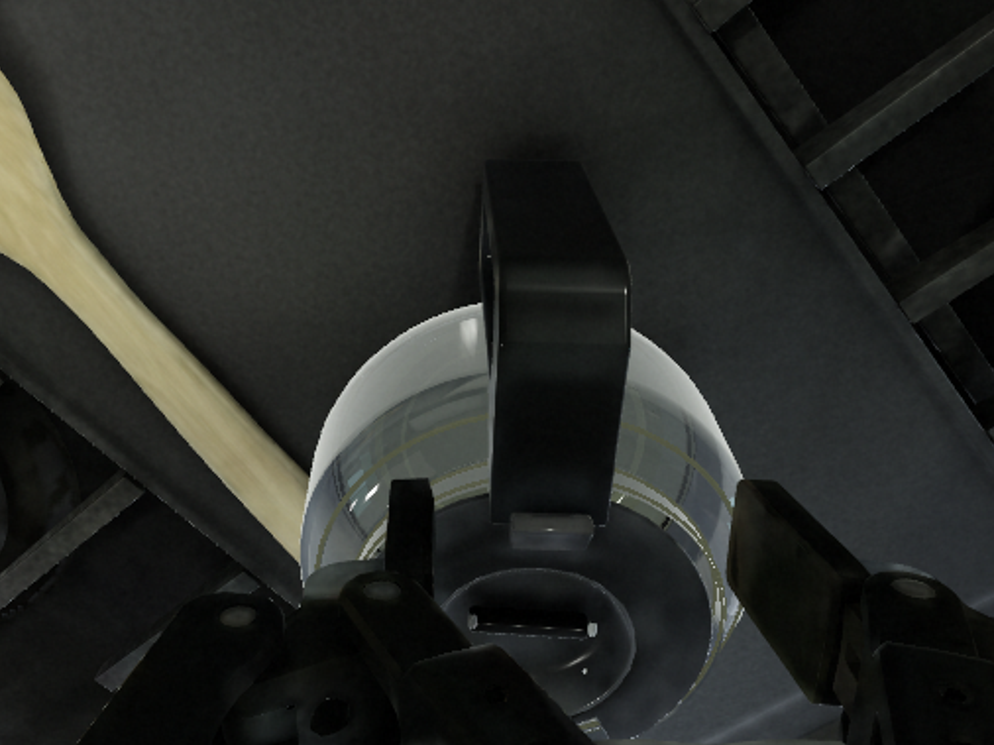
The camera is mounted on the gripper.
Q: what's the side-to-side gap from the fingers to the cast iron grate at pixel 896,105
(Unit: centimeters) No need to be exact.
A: right 10 cm
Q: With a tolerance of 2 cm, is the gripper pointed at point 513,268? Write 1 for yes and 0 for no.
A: 0
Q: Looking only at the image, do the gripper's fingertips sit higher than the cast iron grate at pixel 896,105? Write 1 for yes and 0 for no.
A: 0
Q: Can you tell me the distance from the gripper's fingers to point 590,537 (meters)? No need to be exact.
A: 0.03 m
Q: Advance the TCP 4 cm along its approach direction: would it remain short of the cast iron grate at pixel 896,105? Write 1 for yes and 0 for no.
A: 1
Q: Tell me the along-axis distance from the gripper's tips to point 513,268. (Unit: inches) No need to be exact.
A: 1 in
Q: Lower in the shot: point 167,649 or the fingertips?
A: point 167,649
